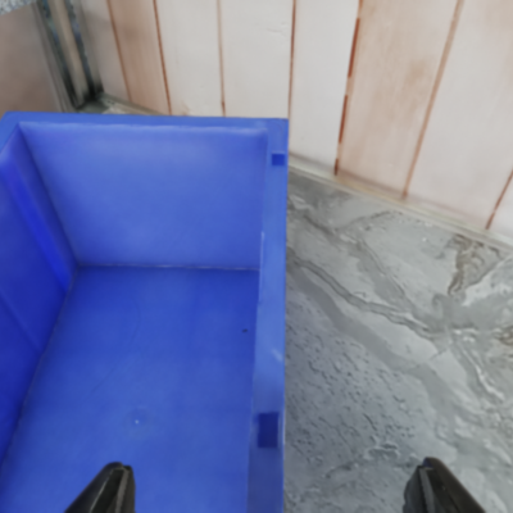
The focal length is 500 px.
the spot at pixel (86,336) lateral side vs the fingertips: Left.
TCP lateral offset to the spot at pixel (317,212): Right: 3.3 centimeters.
measured fingertip distance to the spot at pixel (127,201): 23.2 centimeters.
